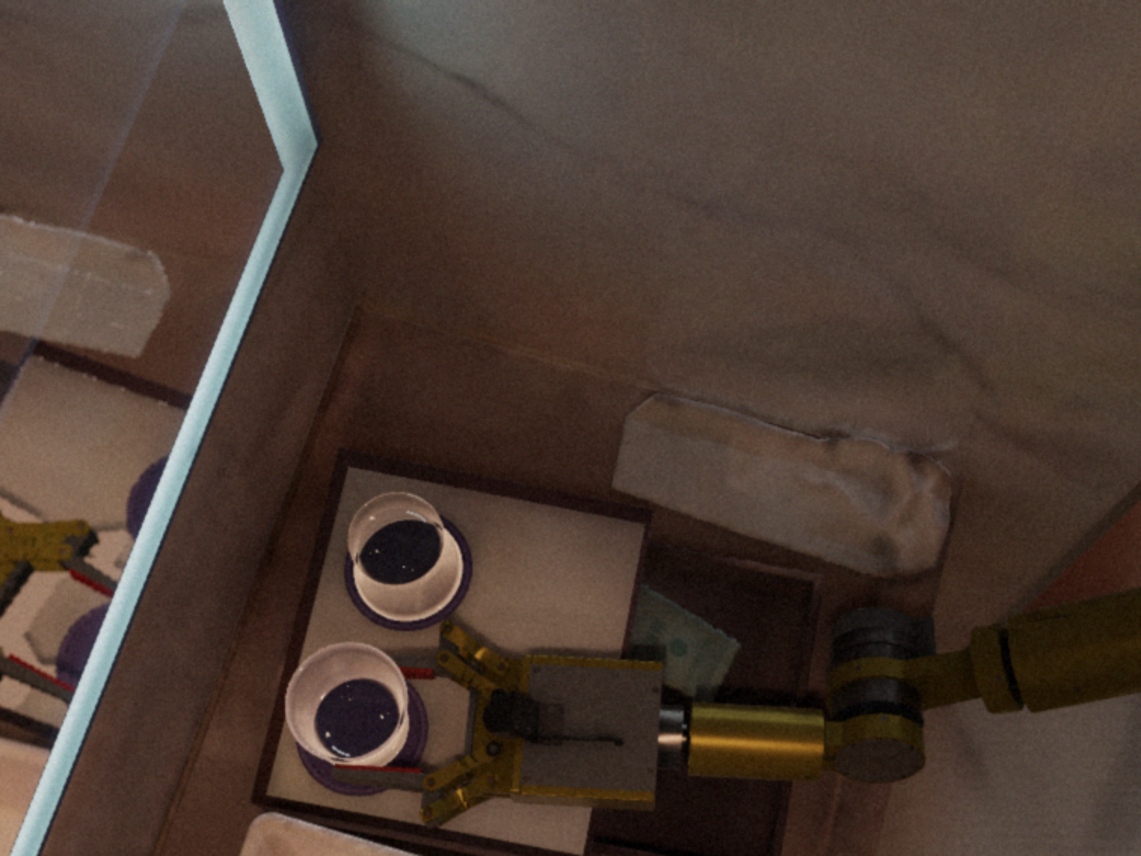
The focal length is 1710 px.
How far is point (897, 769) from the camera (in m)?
1.142
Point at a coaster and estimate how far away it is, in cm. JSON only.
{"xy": [459, 542], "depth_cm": 121.5}
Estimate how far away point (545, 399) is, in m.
1.359
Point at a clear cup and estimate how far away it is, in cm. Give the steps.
Pixel: (325, 699)
Edge pixels: (285, 705), (407, 705)
Apparent span = 407 − 285 = 122 px
True span ≈ 7.5 cm
Depth = focal length × true span ÷ apparent span = 1710 × 7.5 ÷ 122 = 105.1 cm
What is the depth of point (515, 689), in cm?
113.0
